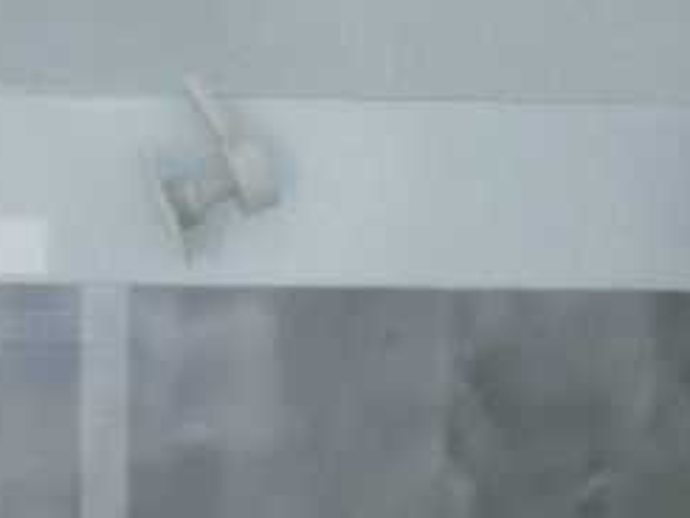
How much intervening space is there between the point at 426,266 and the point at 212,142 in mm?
88

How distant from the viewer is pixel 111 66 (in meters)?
0.569

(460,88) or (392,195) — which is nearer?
(392,195)

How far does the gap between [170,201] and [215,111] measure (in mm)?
37

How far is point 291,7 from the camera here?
0.758 meters

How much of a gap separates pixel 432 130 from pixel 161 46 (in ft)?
0.936

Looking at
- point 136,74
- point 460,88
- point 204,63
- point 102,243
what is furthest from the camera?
point 460,88

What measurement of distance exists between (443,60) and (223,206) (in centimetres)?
52.0

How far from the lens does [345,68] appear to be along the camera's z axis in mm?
830

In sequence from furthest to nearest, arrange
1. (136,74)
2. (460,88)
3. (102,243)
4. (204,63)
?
1. (460,88)
2. (204,63)
3. (136,74)
4. (102,243)

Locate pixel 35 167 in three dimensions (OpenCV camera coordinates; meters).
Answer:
(-0.110, -0.032, 0.374)

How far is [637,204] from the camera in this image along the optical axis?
15.15 inches

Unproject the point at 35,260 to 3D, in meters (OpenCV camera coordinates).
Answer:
(-0.110, 0.001, 0.374)

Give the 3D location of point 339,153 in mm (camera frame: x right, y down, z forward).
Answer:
(-2, -38, 379)

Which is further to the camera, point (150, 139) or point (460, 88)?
point (460, 88)

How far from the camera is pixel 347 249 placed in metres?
0.380

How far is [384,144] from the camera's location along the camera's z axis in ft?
1.247

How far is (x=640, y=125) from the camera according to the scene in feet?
1.262

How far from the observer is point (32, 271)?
14.74 inches

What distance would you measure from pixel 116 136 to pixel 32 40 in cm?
17.4

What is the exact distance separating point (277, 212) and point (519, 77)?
0.531 meters

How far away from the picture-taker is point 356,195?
0.380 m

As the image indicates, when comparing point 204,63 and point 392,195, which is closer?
point 392,195
